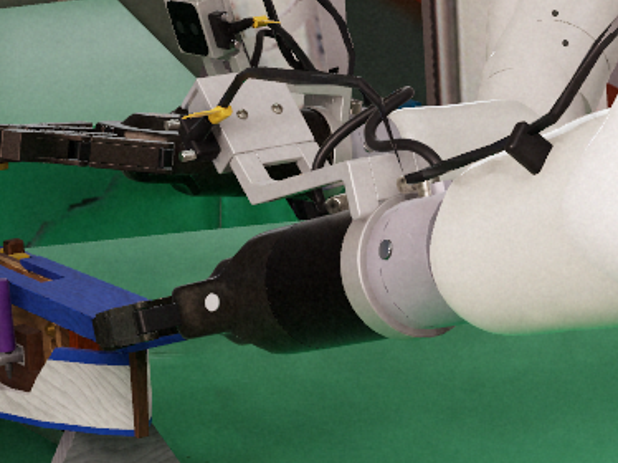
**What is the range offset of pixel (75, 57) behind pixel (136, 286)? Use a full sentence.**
The camera's distance to pixel (75, 57) is greater than its distance to pixel (136, 286) by 1.35 metres.

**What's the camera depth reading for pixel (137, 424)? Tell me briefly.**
The camera is separated from pixel (137, 424) by 1.17 metres.

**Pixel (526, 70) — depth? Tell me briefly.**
The scene depth at pixel (526, 70) is 1.54 metres.

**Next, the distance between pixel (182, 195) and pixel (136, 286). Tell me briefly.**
The estimated distance from pixel (136, 286) to pixel (182, 195) is 0.87 metres.

